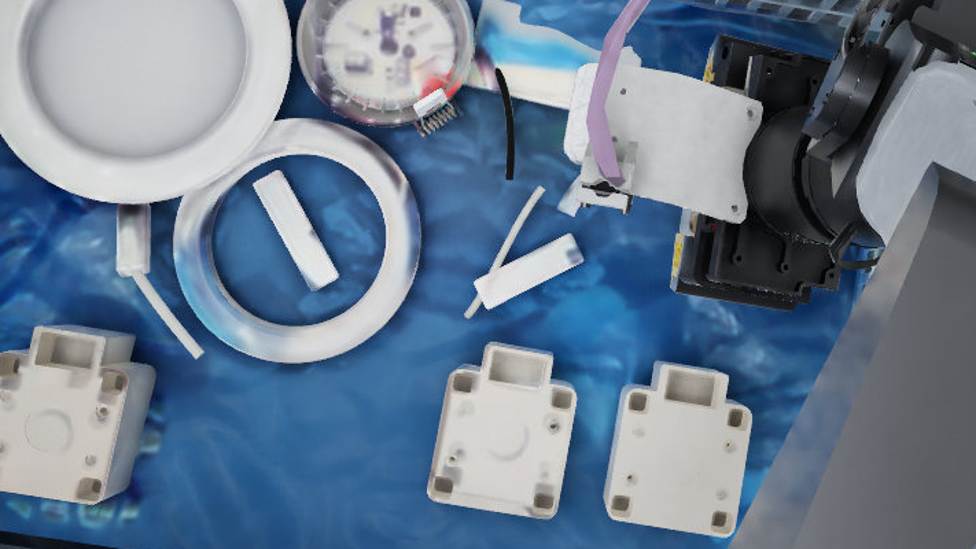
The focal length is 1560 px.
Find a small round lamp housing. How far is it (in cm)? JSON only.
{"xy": [372, 43], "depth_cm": 79.7}
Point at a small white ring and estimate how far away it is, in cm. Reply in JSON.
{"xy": [201, 265], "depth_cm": 77.0}
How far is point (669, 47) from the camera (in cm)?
81.3
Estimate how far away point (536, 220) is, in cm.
80.3
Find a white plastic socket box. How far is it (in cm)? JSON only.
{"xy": [507, 427], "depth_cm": 72.9}
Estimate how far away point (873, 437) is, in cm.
27.2
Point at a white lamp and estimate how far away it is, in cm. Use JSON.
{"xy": [110, 13], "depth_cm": 77.4}
